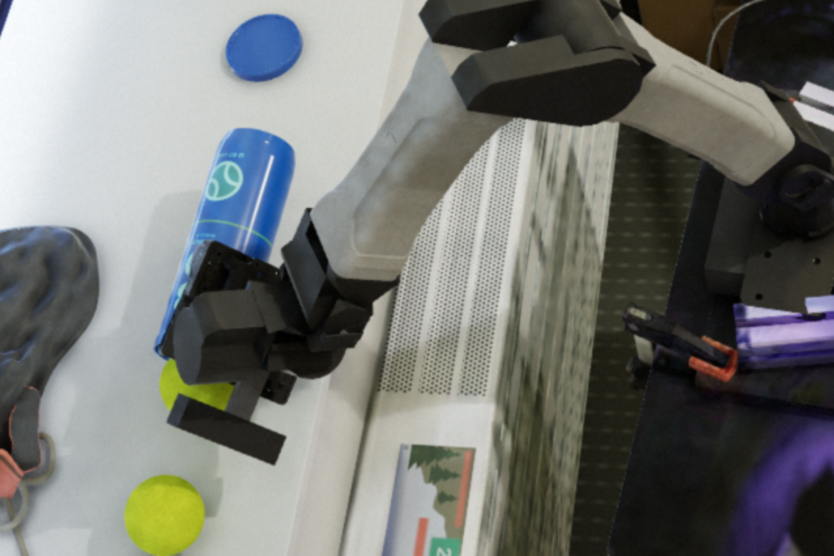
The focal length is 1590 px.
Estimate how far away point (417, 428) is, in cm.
152.0
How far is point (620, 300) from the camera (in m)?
2.235
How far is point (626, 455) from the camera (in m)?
2.106
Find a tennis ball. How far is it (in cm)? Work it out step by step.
Location: (171, 500)
Edge pixels: (124, 515), (204, 515)
Span in pixels = 204 - 124 = 80 px
Physical span: about 6.5 cm
Depth = focal length * physical span / span in pixels = 1590 * 6.5 / 80 = 129.2 cm
